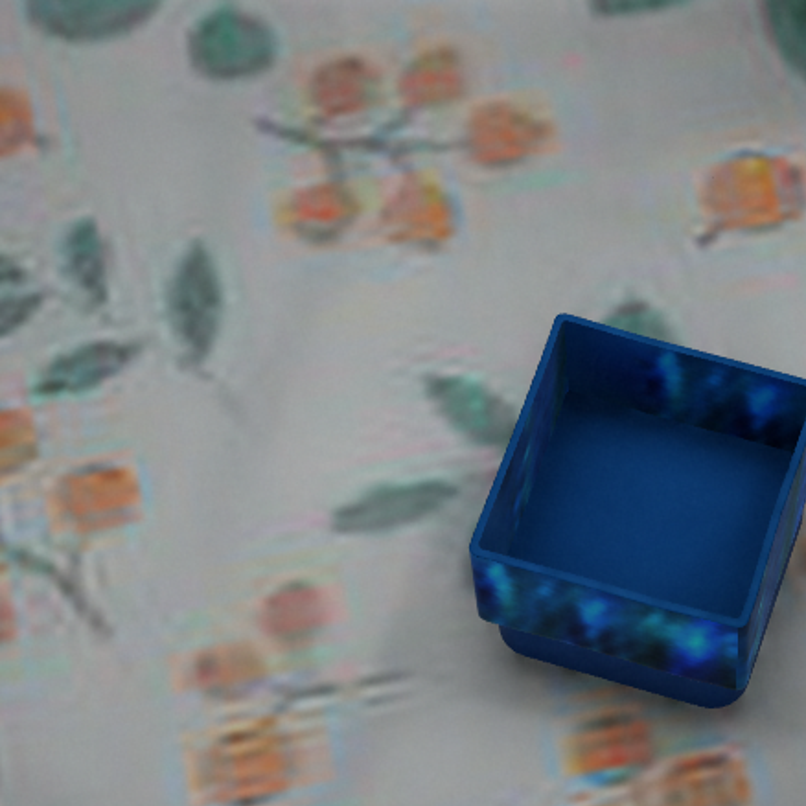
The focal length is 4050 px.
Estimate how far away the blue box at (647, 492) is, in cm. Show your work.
True size: about 7.8 cm
Edges: (594, 677), (689, 347)
Size in pixels = sqrt((689 - 594)^2 + (677 - 347)^2) = 343 px
Distance = focal length * true size / size in pixels = 4050 * 7.8 / 343 = 92.1 cm
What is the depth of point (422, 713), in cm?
90.8
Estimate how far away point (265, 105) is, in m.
0.98
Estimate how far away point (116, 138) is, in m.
0.98
